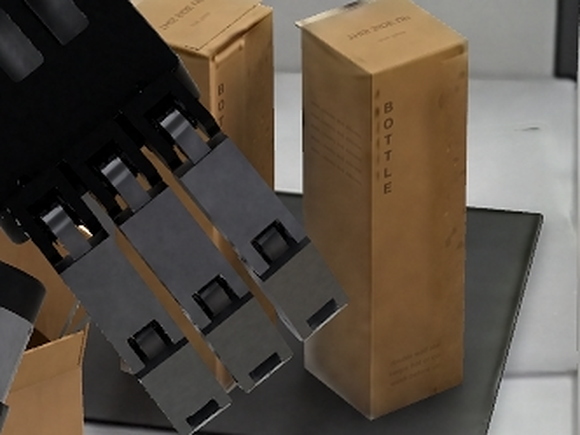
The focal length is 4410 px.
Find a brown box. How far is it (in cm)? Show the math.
Pixel: (362, 152)
Edge pixels: (302, 211), (466, 207)
Span in pixels = sqrt((466 - 302)**2 + (211 - 207)**2) = 164 px
Physical span ~ 8.7 cm
Distance = focal length * physical span / span in pixels = 4410 * 8.7 / 164 = 233.9 cm
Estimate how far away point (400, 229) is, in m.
2.301
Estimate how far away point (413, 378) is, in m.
2.359
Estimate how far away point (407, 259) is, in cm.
231.4
